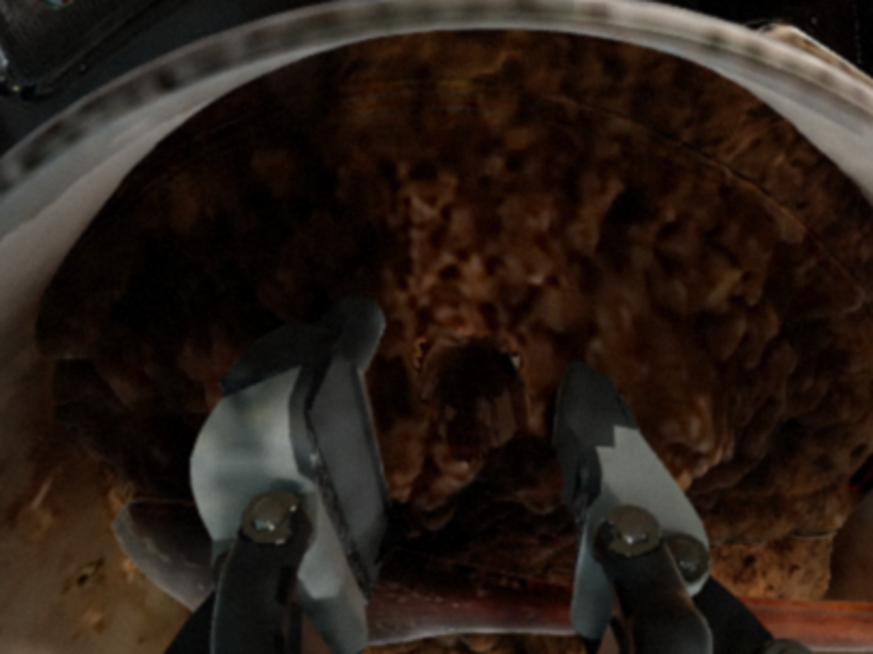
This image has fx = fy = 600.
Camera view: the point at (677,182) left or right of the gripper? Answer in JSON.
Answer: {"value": "right"}
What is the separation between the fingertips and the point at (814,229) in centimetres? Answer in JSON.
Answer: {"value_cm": 8.6}
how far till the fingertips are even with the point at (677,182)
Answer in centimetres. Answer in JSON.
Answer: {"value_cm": 1.5}
